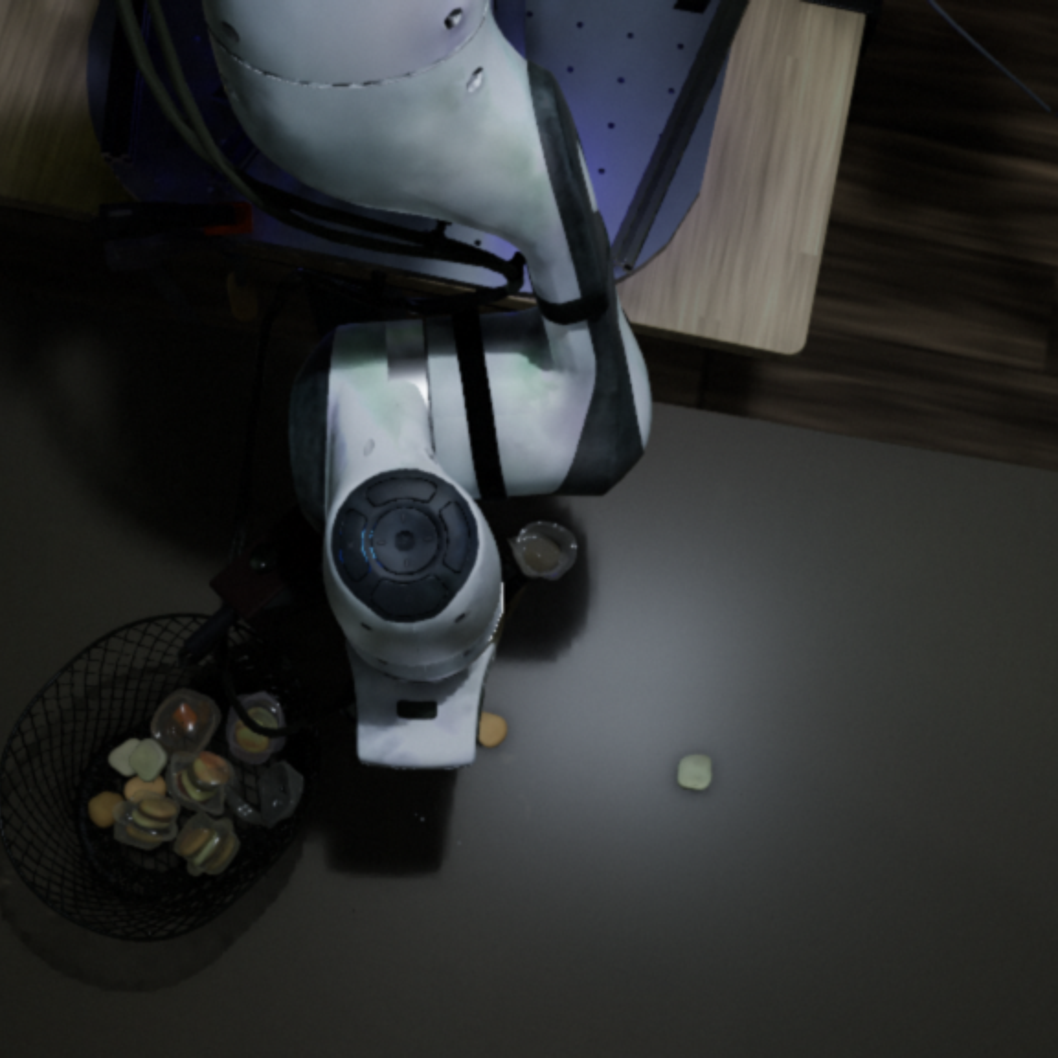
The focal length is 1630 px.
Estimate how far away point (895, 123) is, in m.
2.267
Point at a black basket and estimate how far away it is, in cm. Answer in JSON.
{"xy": [89, 832], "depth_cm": 105.4}
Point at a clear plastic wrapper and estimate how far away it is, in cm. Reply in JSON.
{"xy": [270, 812], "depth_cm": 106.0}
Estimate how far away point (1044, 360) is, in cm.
220.0
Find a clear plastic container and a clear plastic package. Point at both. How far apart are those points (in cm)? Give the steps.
Clear plastic container: pixel (184, 711), depth ~ 104.7 cm
Clear plastic package: pixel (158, 821), depth ~ 102.8 cm
Gap in the image plane ~ 6.8 cm
Depth gap = 104.7 - 102.8 = 1.9 cm
Total distance = sqrt(gap in the image plane**2 + depth gap**2) = sqrt(6.8**2 + 1.9**2) = 7.1 cm
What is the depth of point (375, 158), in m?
0.637
